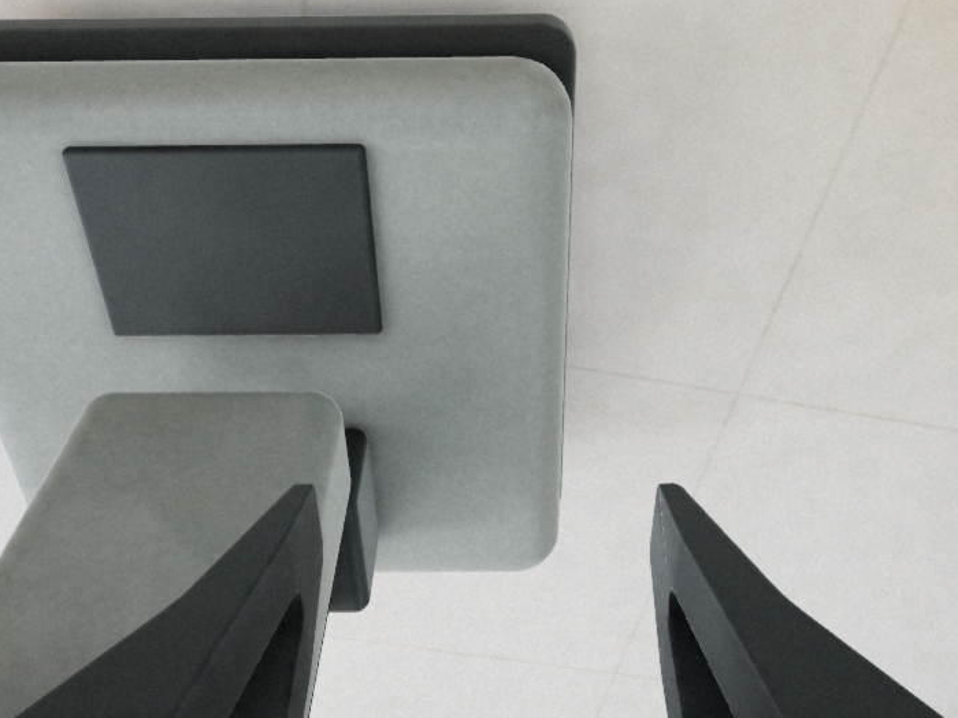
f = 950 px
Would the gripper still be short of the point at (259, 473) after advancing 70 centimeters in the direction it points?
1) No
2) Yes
1
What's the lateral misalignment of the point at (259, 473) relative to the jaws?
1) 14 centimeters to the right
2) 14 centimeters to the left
2
